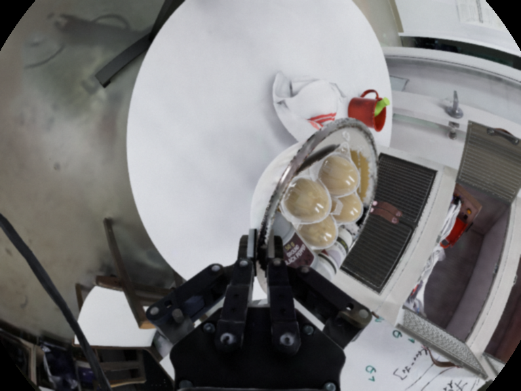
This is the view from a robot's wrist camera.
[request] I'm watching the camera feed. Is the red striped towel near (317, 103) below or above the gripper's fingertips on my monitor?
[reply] Above.
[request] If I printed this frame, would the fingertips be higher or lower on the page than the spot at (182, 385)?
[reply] Higher.
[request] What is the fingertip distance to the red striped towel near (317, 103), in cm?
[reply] About 28.4 cm.
